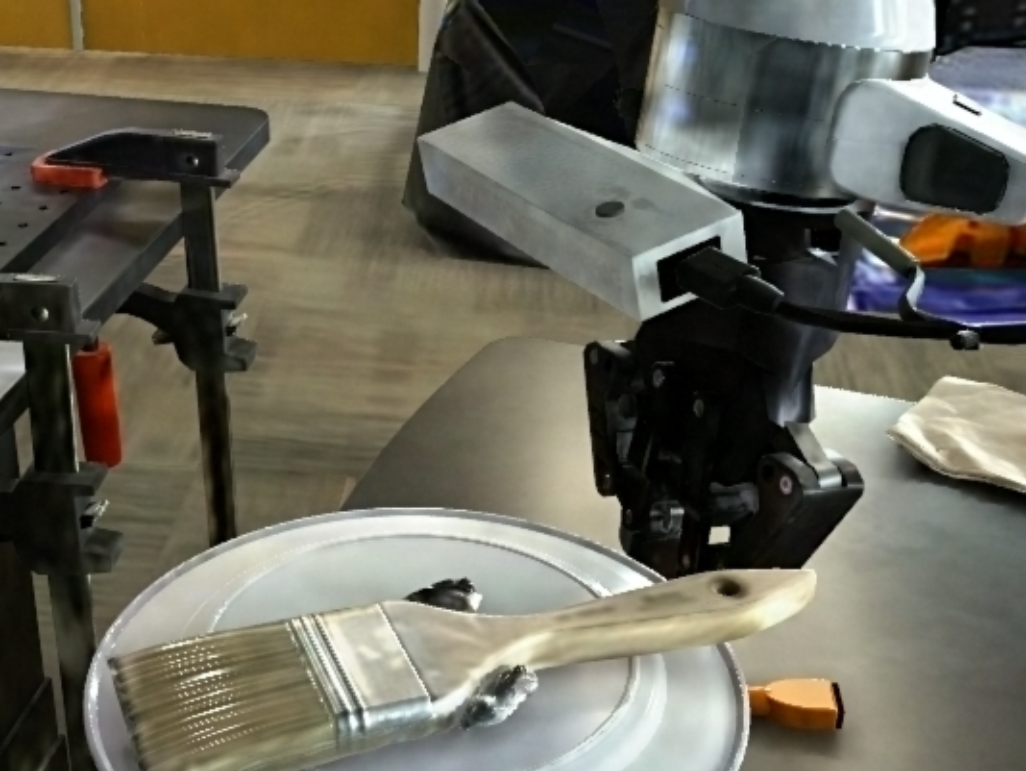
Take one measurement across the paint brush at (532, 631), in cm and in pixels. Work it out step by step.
True size: about 19.5 cm
Edges: (128, 733), (780, 569)
Size in pixels = sqrt((780 - 128)^2 + (733 - 569)^2) = 672 px
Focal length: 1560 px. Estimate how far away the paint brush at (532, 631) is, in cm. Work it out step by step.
Depth = focal length * true size / size in pixels = 1560 * 19.5 / 672 = 45.3 cm
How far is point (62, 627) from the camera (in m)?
0.696
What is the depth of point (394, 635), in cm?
43.2
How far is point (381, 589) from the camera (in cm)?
47.6
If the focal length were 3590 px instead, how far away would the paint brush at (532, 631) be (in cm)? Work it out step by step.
Depth = focal length * true size / size in pixels = 3590 * 19.5 / 672 = 104.2 cm
